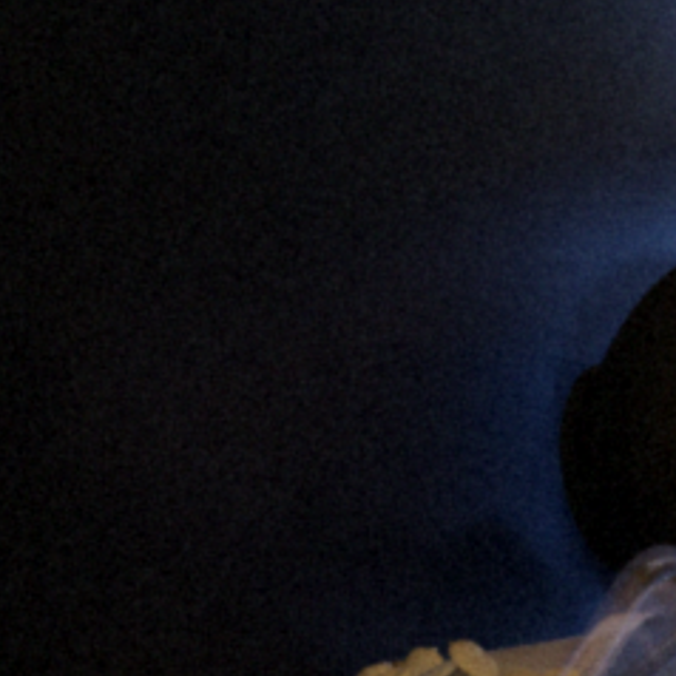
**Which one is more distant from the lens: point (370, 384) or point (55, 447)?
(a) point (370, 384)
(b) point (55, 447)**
(a)

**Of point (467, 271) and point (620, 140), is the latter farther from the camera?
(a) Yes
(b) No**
(a)

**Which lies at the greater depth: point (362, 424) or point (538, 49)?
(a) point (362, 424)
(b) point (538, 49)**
(b)

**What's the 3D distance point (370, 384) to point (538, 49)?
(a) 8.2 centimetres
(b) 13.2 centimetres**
(b)

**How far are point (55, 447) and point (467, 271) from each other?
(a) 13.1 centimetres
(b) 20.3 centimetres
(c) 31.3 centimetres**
(a)

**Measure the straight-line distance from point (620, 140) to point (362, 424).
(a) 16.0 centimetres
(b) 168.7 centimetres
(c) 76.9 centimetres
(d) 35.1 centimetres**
(a)

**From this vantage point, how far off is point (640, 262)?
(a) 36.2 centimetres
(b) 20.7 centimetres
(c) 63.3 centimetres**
(a)

